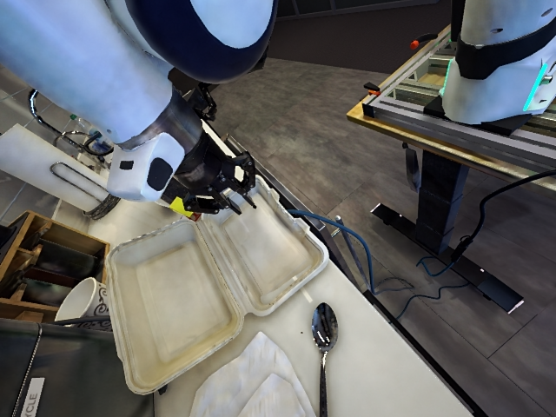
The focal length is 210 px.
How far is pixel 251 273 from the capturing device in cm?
37.4

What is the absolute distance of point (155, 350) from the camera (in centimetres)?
30.9

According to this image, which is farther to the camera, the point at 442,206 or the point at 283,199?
the point at 442,206

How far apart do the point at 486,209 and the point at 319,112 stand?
5.027ft

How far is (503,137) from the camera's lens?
15.58 inches

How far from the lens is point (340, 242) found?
4.150 feet

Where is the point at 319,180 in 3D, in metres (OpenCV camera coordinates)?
(0.309, -0.212, 1.607)

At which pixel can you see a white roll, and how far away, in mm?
(27, 162), 632 mm

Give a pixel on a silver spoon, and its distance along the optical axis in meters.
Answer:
[323, 338], 0.279 meters

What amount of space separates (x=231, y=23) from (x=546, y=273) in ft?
4.37

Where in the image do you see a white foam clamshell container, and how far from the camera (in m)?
[172,288], 0.367 m

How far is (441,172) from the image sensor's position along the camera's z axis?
0.55 meters

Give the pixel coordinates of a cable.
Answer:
(366, 247)

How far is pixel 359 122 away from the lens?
0.67 m

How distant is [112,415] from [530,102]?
82.4cm

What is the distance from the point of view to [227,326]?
337mm

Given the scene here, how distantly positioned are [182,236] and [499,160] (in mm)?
634

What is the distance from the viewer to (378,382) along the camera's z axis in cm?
23.5

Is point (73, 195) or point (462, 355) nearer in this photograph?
point (73, 195)

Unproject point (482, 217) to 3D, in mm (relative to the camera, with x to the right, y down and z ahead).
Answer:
(485, 22, 508)

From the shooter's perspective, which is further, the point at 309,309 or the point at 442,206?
the point at 442,206
